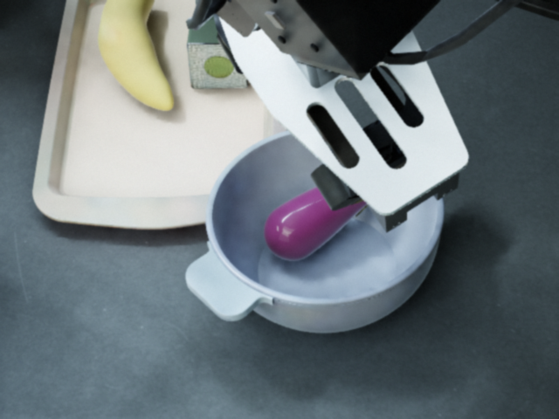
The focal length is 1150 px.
(1) Say the depth of the spot at pixel (79,29).
Solution: 75.5 centimeters
(2) In this picture, how far from the camera is the spot at pixel (236,15)?
Solution: 39.0 centimeters
(3) the camera and the spot at pixel (162,352) less than 30 centimeters apart?
Solution: no
(4) In this image, which is closer: the spot at pixel (405,61) or the spot at pixel (13,125)?
Solution: the spot at pixel (405,61)
(5) What depth does the camera see the spot at pixel (496,401) at?
Solution: 56.9 centimeters
(6) For this image, determine the depth of the spot at pixel (13,192).
Solution: 67.6 centimeters
